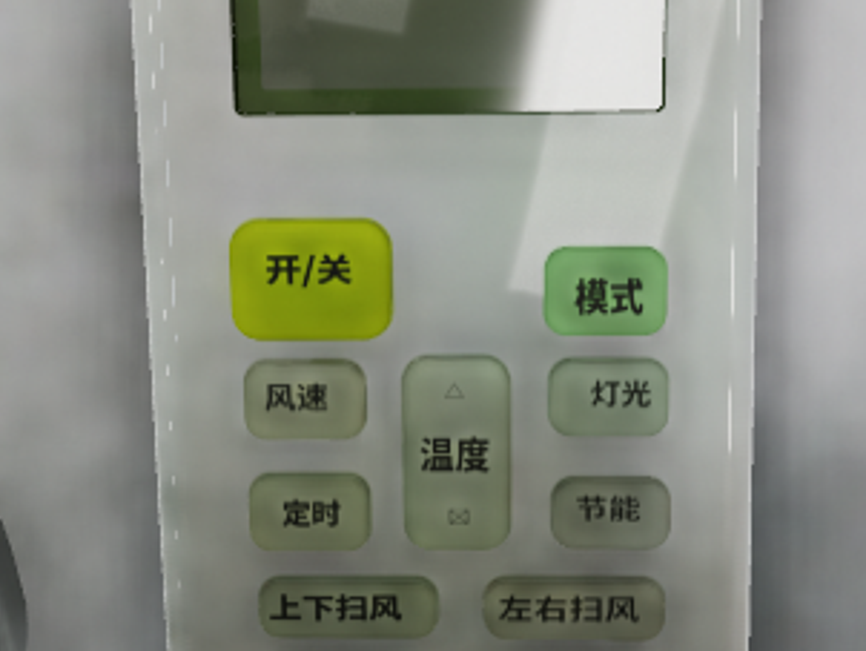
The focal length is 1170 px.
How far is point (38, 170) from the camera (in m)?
0.119
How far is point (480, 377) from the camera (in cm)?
10.2
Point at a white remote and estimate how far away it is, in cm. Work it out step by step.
Position in the image: (440, 336)
Edge pixels: (146, 260), (757, 260)
Size in pixels = 757 - 146 = 611 px
Physical size ≈ 5.3 cm
Depth = focal length * physical size / size in pixels = 1170 * 5.3 / 611 = 10.1 cm
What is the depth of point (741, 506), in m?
0.105
